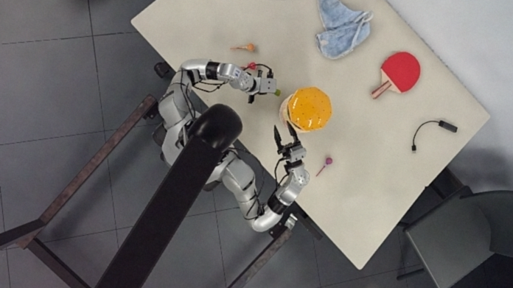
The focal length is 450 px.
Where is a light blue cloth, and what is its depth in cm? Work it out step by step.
Position in the image: (351, 28)
Edges: (322, 23), (369, 24)
Span in the image = √((369 − 322)² + (24 − 23)²) = 47 px
Real span ≈ 18.3 cm
Depth = focal length × real span ÷ span in the image = 450 × 18.3 ÷ 47 = 175.2 cm
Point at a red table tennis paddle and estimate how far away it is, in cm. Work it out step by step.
Position in the image: (406, 68)
Edges: (381, 71), (414, 85)
Span in the image = √((414 − 381)² + (85 − 71)²) = 36 px
Real span ≈ 14.8 cm
Depth = focal length × real span ÷ span in the image = 450 × 14.8 ÷ 36 = 185.0 cm
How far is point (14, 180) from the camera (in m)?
2.190
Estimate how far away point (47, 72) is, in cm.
227.6
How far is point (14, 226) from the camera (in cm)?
216.8
